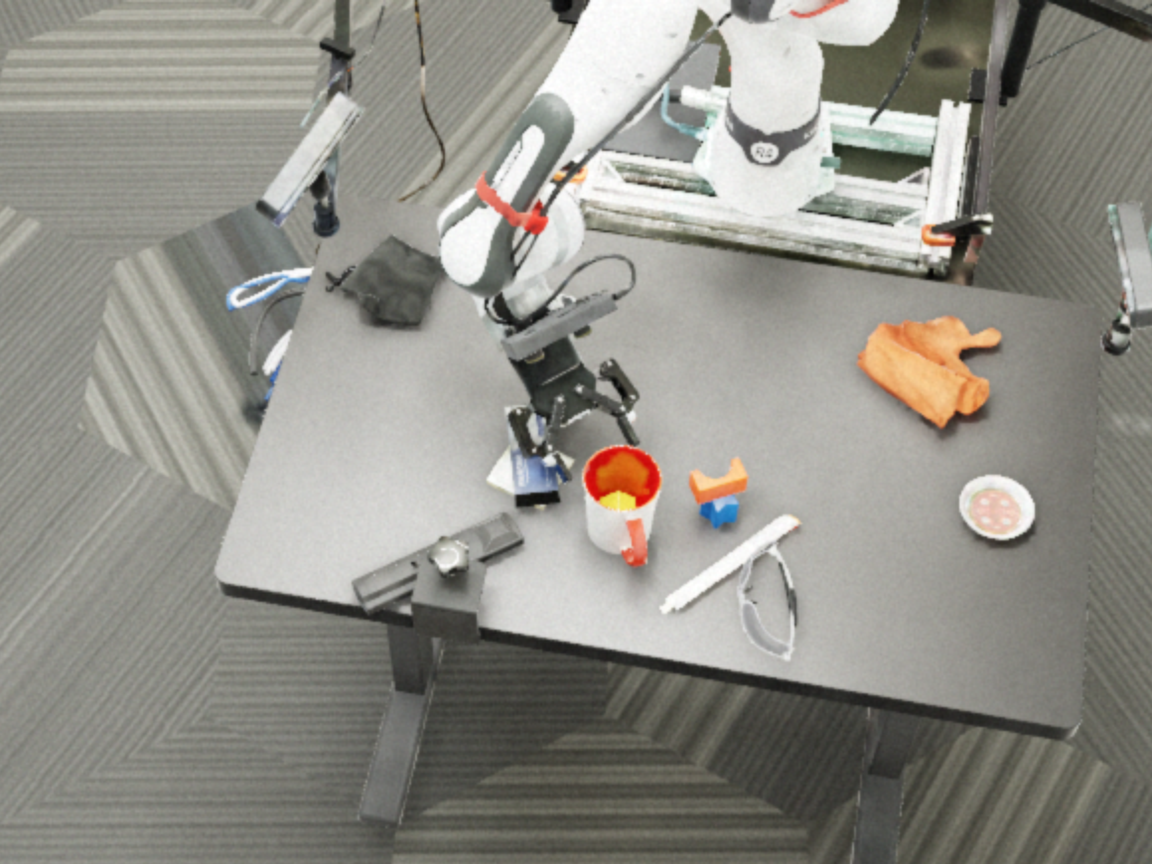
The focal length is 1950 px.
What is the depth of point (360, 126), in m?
3.79
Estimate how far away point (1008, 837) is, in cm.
296.6
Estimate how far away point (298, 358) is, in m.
2.42
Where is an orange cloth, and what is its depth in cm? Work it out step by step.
Pixel: (944, 380)
Edge pixels: (884, 324), (988, 392)
Size in the image = sqrt((988 - 884)**2 + (392 - 324)**2) = 124 px
Actual size ~ 15.6 cm
Distance from the camera = focal length * actual size / size in the image = 1950 * 15.6 / 124 = 245.3 cm
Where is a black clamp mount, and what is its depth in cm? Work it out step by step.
Pixel: (443, 608)
Edge pixels: (415, 586), (482, 592)
Size in the image = sqrt((482 - 415)**2 + (592 - 586)**2) = 67 px
Actual size ~ 7.6 cm
Distance from the camera = focal length * actual size / size in the image = 1950 * 7.6 / 67 = 221.2 cm
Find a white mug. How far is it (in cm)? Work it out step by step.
Pixel: (628, 539)
Edge pixels: (608, 551), (628, 445)
Size in the image = sqrt((628 - 608)**2 + (551 - 445)**2) = 108 px
Actual size ~ 12.9 cm
Distance from the camera = focal length * actual size / size in the image = 1950 * 12.9 / 108 = 232.9 cm
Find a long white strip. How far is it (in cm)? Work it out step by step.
Pixel: (680, 600)
Edge pixels: (659, 611), (794, 518)
Size in the image = sqrt((794 - 659)**2 + (611 - 518)**2) = 164 px
Actual size ~ 20.1 cm
Distance from the camera = focal length * actual size / size in the image = 1950 * 20.1 / 164 = 239.0 cm
